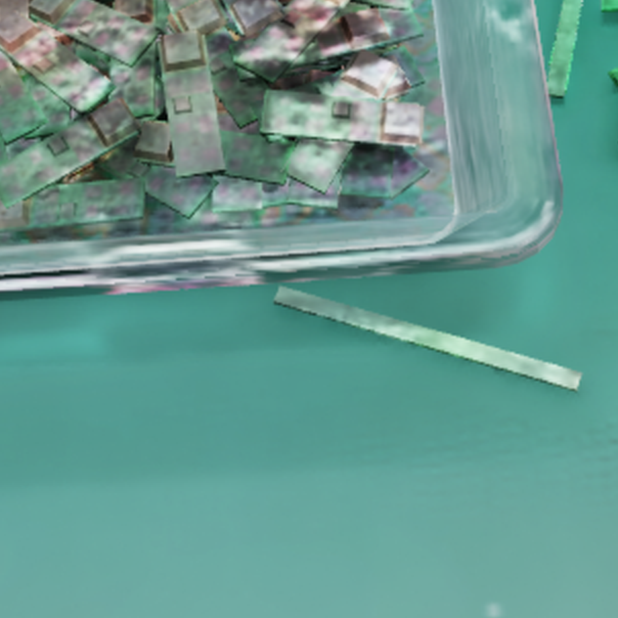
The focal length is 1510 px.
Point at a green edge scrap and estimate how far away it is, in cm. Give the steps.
Position in the image: (555, 377)
Endpoints: (276, 295), (578, 382)
Apparent size = √((578 - 276)² + (382 - 295)²) = 314 px
True size ≈ 6.2 cm
Depth = focal length · true size / apparent size = 1510 · 6.2 / 314 = 29.8 cm
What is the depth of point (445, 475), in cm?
28.1
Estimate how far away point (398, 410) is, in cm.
28.9
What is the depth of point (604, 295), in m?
0.30
